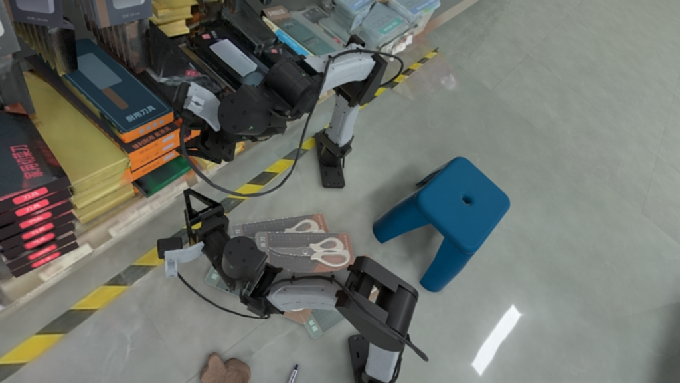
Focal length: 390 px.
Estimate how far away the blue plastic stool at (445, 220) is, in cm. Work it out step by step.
Real size ≈ 21.0 cm
Edge pixels: (416, 190), (476, 252)
Size in pixels = √((476 − 416)² + (252 − 190)²) = 86 px
Depth = focal length × real size ÷ size in pixels = 390 × 21.0 ÷ 86 = 95.2 cm
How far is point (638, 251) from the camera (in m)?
1.463
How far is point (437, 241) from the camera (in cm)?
117.6
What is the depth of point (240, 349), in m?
0.845
